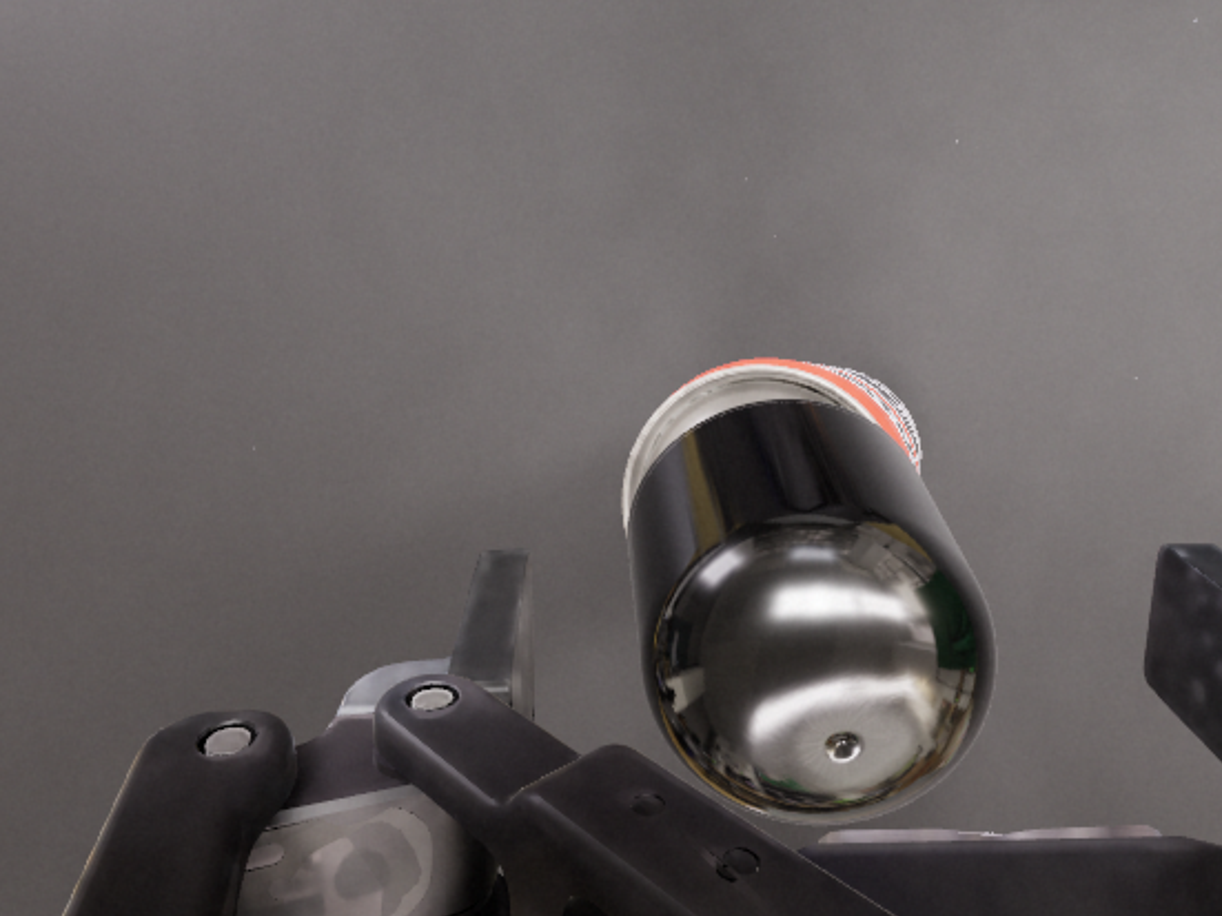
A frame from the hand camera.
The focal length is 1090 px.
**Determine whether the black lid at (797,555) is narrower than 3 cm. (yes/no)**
No

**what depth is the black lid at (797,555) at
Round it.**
~15 cm

